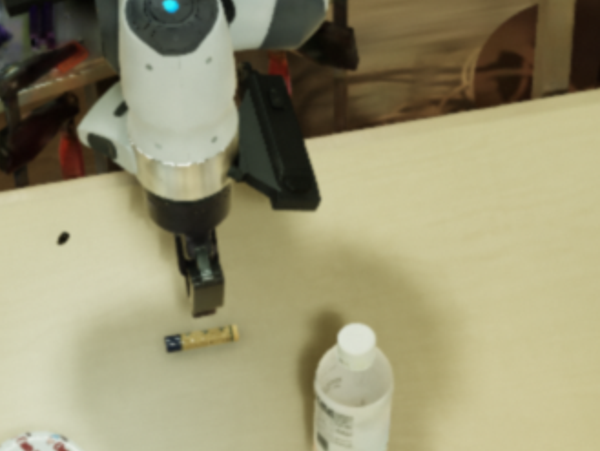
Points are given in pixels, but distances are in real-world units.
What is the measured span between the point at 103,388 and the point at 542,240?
45.6 cm

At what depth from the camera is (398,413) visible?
154.3 cm

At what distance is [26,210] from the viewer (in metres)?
1.684

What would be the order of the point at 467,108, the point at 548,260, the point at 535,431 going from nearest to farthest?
the point at 535,431 < the point at 548,260 < the point at 467,108

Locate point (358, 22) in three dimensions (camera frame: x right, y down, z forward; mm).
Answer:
(101, -351, 2919)

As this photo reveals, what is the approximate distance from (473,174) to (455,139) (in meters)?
0.049

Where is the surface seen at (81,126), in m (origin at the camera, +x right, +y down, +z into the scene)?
(-0.177, -0.080, 1.367)

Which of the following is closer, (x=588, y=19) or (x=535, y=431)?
(x=535, y=431)

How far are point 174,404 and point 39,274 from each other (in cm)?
20.0

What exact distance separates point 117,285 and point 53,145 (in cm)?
115.4

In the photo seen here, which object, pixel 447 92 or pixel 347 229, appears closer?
pixel 347 229

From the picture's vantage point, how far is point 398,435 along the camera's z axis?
152.9cm

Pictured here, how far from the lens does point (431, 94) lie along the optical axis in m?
2.819

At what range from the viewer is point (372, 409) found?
54.07 inches

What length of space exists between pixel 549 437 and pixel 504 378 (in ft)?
0.238

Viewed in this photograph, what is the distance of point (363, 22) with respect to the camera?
2.919m

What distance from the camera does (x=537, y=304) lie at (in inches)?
63.73

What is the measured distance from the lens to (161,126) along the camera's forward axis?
1.279 meters

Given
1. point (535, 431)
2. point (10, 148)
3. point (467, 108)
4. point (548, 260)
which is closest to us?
point (535, 431)

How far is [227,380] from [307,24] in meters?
0.390

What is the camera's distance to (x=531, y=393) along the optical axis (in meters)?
1.557

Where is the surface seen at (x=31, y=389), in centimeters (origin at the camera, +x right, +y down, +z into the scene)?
(-24.7, 15.1, 155.7)

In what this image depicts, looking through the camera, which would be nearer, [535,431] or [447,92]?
[535,431]
